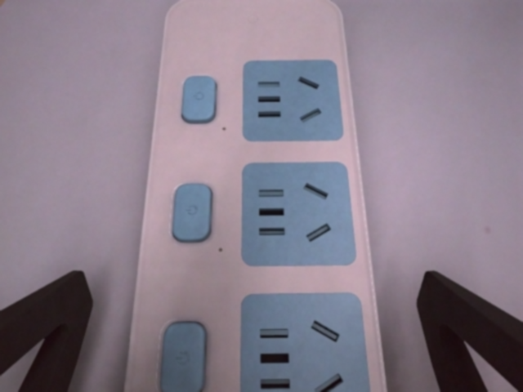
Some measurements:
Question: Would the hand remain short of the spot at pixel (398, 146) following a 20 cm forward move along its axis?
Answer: nope

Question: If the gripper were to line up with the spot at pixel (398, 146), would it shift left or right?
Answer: right

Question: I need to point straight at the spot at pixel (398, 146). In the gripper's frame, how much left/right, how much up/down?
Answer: right by 5.9 cm, up by 1.8 cm

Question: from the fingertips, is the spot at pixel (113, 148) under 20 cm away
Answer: yep

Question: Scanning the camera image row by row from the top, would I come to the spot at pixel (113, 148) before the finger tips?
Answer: yep

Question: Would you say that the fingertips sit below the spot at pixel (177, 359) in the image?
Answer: nope

